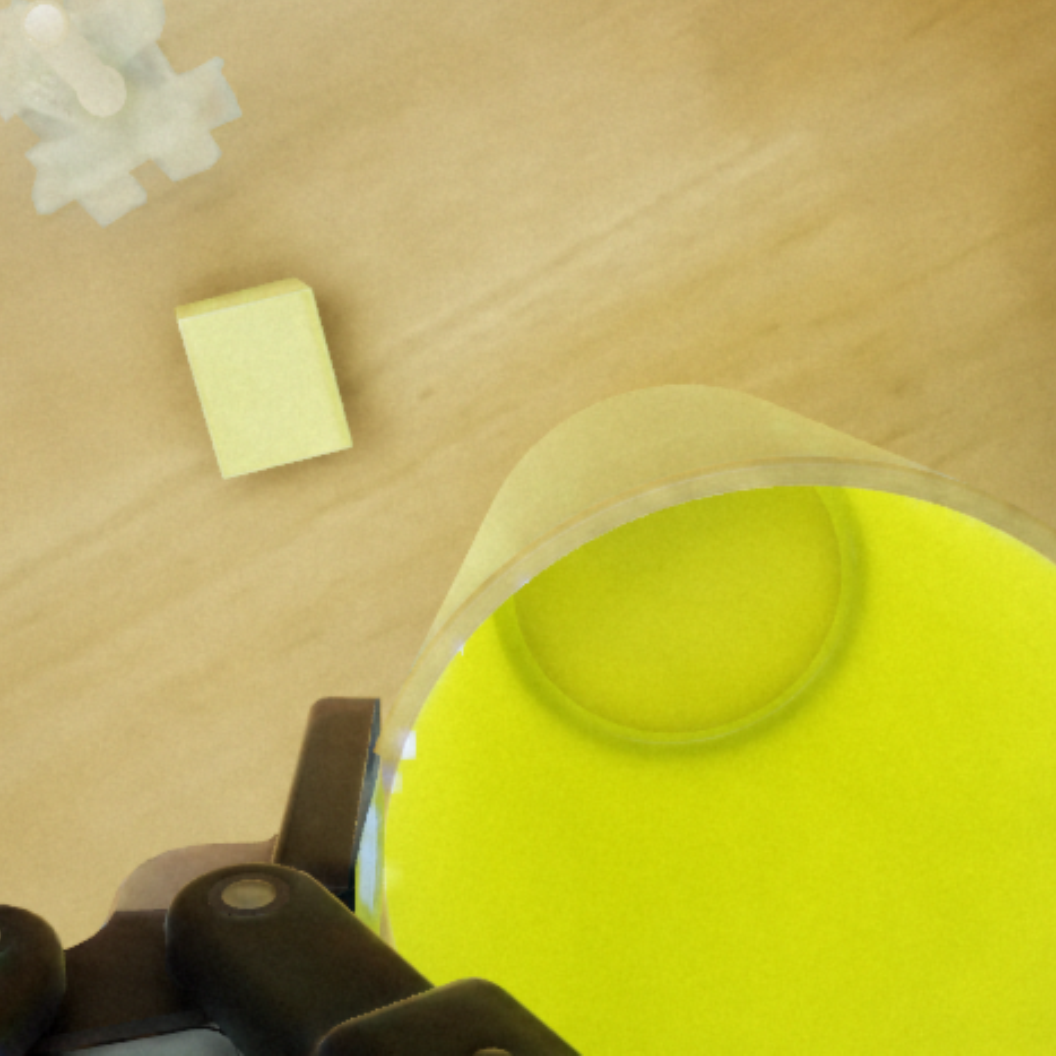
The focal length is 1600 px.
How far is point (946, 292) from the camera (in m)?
0.345
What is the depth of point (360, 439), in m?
0.353
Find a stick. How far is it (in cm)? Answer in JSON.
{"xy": [68, 62], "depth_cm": 25.4}
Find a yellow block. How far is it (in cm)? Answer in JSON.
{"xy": [256, 417], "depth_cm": 32.3}
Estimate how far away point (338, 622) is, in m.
0.365
